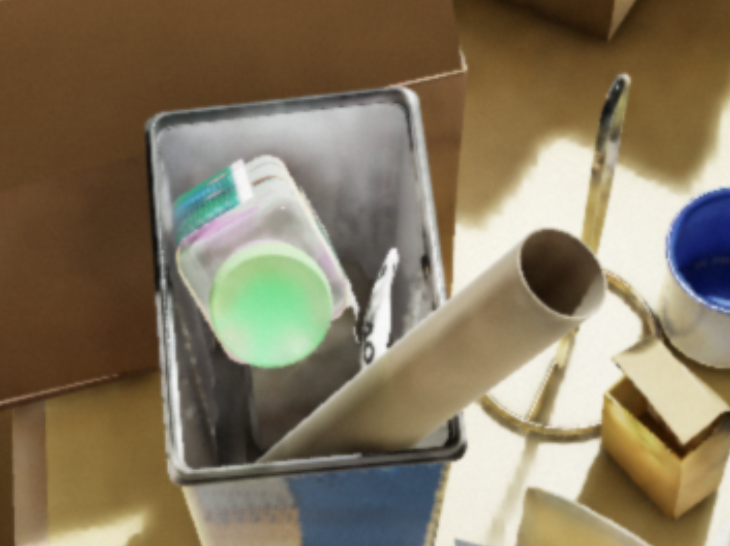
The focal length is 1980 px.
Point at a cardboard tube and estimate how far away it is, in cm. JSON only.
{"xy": [507, 319], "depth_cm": 86.4}
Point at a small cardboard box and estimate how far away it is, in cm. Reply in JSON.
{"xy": [644, 406], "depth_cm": 133.4}
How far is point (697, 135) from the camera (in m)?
1.434
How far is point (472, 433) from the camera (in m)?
1.356
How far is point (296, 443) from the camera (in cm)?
101.9
